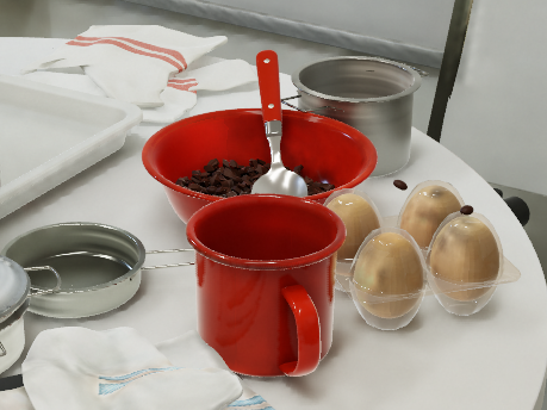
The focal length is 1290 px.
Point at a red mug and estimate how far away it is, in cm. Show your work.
Location: (266, 329)
Edge pixels: (266, 193), (266, 376)
Size in the image = 376 - 193 = 183 px
Physical size ≈ 11.3 cm
Depth = focal length * physical size / size in the image = 1290 * 11.3 / 183 = 79.7 cm
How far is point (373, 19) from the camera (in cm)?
174.2
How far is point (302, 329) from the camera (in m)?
0.696
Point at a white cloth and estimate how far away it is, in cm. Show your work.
Location: (123, 76)
Edge pixels: (22, 73), (254, 73)
Size in the image = 254 - 22 = 232 px
Physical size ≈ 21.4 cm
Depth = focal length * physical size / size in the image = 1290 * 21.4 / 232 = 119.0 cm
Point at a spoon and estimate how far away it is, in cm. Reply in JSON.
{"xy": [298, 186], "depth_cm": 91.0}
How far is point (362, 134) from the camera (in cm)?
92.5
